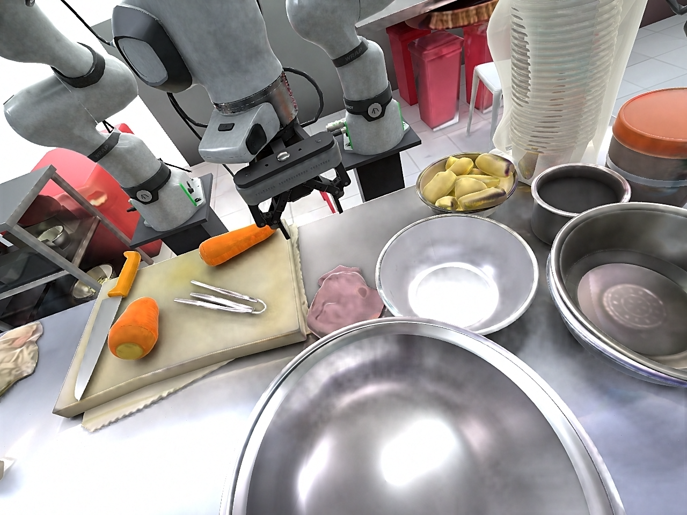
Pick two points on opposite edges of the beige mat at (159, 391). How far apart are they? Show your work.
Actual size ≈ 26.2 cm
Edge pixels: (81, 424), (220, 366)
Apparent size = √((220 − 81)² + (424 − 366)²) = 151 px
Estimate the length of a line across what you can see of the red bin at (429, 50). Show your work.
Actual size ≈ 32.1 cm
Edge pixels: (415, 84), (460, 76)
Apparent size = √((460 − 415)² + (84 − 76)²) = 46 px
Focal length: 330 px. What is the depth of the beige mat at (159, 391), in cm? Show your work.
Distance = focal length × actual size ÷ apparent size = 330 × 26.2 ÷ 151 = 57.3 cm
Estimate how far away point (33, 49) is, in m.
0.574
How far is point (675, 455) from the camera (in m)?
0.354
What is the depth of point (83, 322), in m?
0.755
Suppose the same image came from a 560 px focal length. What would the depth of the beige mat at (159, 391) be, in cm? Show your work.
Distance = focal length × actual size ÷ apparent size = 560 × 26.2 ÷ 151 = 97.2 cm
